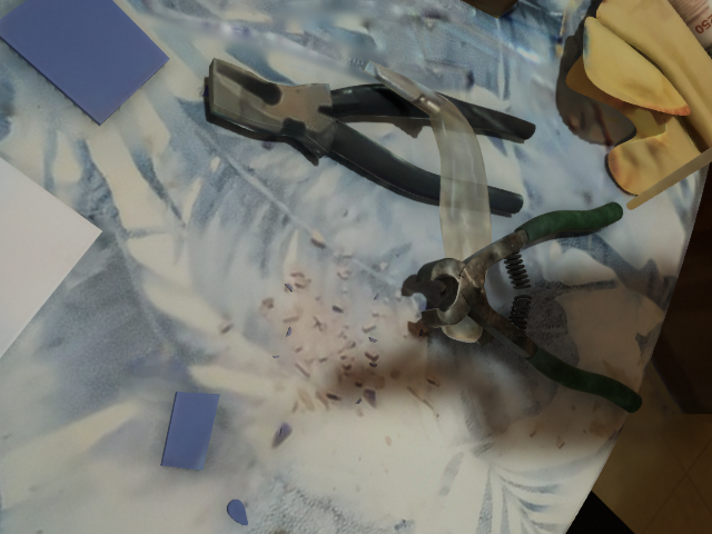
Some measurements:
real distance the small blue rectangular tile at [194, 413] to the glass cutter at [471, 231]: 7.1 in.
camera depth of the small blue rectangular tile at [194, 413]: 14.5 in.
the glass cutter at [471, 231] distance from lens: 17.2 in.
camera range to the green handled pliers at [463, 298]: 16.2 in.
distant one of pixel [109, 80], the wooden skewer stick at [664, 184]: Pixel [109, 80].
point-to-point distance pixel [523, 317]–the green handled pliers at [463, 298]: 2.1 in.
